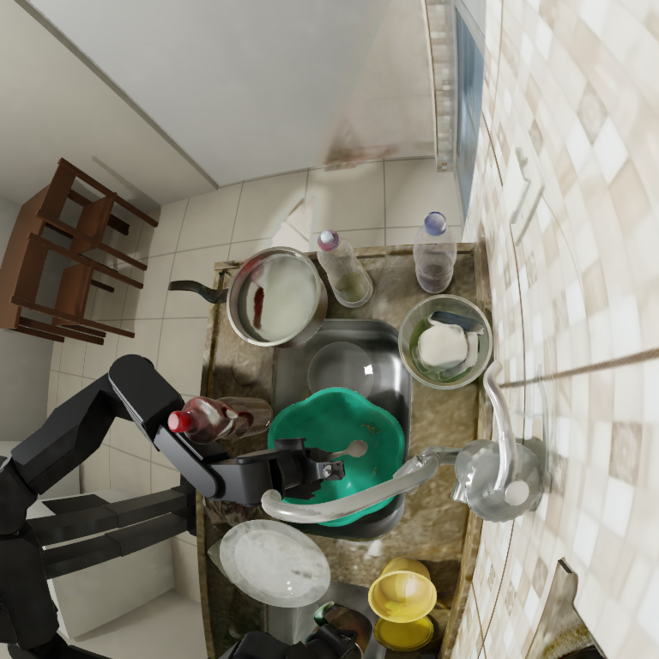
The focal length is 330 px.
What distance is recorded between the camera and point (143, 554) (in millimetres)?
1322

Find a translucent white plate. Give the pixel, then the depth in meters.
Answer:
[286,577], 0.502 meters

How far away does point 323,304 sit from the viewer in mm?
584

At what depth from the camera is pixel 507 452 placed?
7.75 inches

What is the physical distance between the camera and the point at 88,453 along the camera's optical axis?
1.487ft

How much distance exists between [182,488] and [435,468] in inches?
39.67

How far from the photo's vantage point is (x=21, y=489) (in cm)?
31.9

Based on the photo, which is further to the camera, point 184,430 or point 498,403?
point 184,430

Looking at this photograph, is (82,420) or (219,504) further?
(219,504)

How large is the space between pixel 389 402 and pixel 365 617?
0.482 m

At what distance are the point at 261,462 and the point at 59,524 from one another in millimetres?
605

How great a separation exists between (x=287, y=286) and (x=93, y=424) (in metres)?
0.449

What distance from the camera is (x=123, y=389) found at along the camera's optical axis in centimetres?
48.0

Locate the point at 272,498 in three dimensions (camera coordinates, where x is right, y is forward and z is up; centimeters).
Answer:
(-4.8, 25.1, -14.3)

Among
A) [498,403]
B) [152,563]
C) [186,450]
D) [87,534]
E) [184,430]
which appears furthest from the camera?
[152,563]

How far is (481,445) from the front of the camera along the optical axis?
0.270 metres

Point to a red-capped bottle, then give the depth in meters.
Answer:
[205,422], 0.420 meters

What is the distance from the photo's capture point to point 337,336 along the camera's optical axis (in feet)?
2.351

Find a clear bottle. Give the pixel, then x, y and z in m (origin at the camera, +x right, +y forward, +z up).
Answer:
(338, 270), at (0.013, 0.463, 0.084)

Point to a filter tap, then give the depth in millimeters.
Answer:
(492, 480), 215 millimeters

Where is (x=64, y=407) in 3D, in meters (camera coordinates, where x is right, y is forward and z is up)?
(-0.479, 0.446, -0.140)
